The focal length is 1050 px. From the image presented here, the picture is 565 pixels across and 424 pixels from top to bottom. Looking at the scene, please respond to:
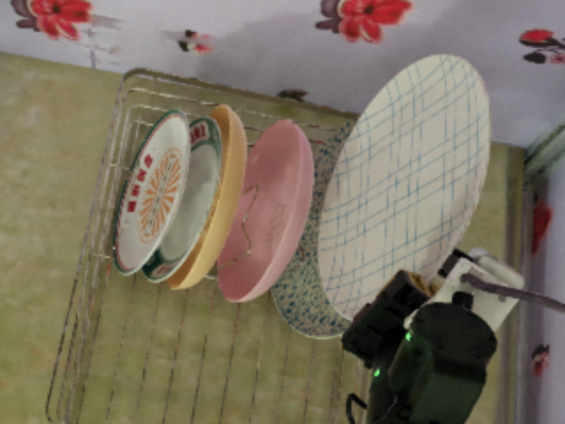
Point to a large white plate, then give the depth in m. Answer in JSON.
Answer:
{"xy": [371, 216], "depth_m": 1.004}

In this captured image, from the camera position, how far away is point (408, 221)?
3.100 feet

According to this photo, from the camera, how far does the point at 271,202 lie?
45.04 inches

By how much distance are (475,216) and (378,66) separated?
0.744 feet

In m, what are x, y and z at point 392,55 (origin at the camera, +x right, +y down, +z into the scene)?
(0.118, -0.167, 1.167)

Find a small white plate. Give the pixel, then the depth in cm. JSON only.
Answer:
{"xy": [135, 241], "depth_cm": 112.8}

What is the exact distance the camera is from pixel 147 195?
1144 mm

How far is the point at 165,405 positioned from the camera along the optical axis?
112.5cm

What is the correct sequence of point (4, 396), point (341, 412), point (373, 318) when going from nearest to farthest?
point (373, 318) < point (4, 396) < point (341, 412)

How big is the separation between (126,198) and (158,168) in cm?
6.2

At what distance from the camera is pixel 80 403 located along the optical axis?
42.33 inches

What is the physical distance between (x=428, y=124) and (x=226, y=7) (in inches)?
10.70

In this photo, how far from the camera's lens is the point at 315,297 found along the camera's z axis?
1.112 m

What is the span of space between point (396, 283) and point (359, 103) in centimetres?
45.4

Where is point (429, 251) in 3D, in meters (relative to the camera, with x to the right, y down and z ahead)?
(0.124, 0.034, 0.902)

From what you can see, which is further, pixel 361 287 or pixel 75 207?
pixel 75 207

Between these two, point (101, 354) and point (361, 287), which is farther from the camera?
point (101, 354)

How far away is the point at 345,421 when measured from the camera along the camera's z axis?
3.807 feet

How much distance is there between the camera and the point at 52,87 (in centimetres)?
122.8
